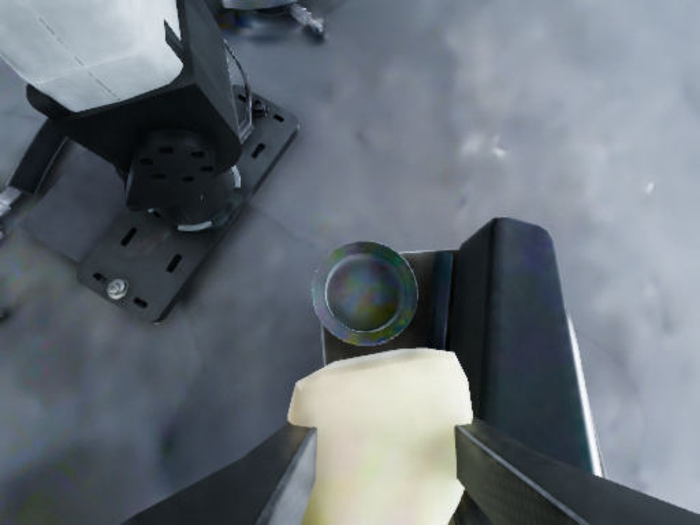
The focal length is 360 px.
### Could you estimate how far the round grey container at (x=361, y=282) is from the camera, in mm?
The round grey container at (x=361, y=282) sits about 152 mm away.

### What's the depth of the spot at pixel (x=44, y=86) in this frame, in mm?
Depth: 130 mm.

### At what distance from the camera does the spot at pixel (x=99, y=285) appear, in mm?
That's 257 mm.

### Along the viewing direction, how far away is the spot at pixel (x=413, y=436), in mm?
Maybe 69 mm.

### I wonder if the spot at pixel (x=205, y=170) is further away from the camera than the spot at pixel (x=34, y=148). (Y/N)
N

